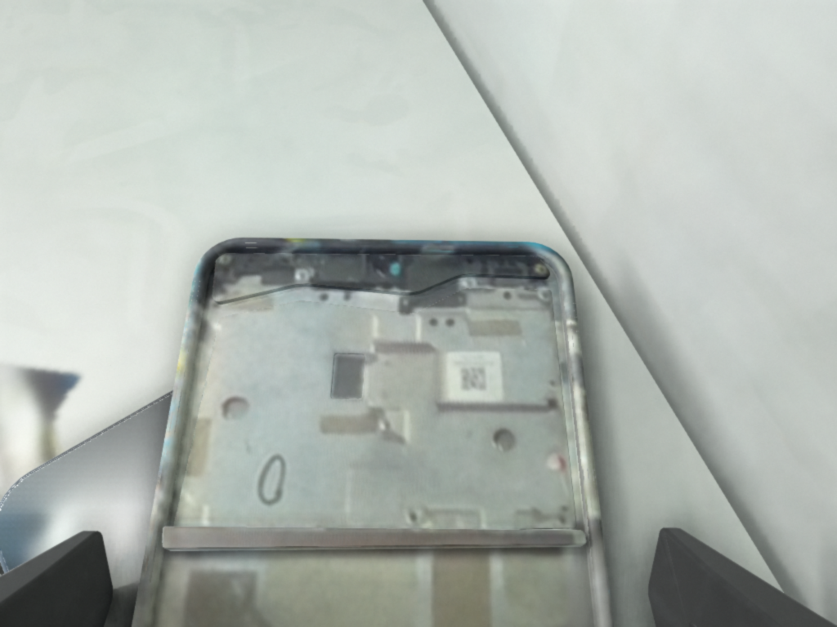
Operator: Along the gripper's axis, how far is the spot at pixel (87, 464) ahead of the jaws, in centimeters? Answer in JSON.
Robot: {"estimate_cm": 1.7}
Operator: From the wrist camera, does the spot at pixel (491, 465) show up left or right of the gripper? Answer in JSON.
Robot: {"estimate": "right"}
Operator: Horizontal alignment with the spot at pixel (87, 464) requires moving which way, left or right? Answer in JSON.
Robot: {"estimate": "left"}
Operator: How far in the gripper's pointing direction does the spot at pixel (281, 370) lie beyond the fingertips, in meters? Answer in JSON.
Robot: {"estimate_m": 0.028}
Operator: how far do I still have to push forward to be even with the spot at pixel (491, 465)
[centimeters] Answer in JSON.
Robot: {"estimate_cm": 1.5}
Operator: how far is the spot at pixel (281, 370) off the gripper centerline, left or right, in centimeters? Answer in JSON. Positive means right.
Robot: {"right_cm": -1.9}
